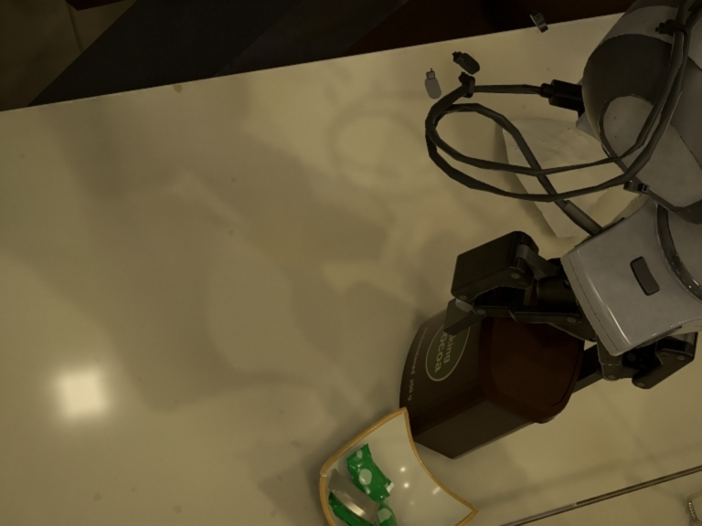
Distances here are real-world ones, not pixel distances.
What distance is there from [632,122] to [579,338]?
9.31 inches

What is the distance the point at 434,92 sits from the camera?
1.238 m

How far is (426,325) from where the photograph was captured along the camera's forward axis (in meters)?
1.497

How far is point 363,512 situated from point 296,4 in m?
0.588

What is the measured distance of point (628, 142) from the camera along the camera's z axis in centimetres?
119.3

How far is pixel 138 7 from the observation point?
207.4 centimetres

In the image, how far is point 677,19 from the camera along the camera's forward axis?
3.794ft

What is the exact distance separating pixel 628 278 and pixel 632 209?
0.045 meters

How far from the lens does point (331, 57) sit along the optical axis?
2.016 metres

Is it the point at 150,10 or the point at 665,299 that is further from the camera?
the point at 150,10

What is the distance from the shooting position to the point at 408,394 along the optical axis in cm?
147.1

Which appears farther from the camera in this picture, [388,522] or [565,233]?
[565,233]

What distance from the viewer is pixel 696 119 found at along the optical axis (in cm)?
116.2

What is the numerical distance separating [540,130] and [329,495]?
0.347 m

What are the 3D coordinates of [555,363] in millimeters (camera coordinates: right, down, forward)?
(127, 63, 1416)

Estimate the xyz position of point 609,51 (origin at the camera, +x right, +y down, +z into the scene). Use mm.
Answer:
(135, -110, 1185)

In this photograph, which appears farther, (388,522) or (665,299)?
(388,522)

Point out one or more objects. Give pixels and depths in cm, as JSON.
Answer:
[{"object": "silver candy", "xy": [352, 496], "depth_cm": 140.5}]
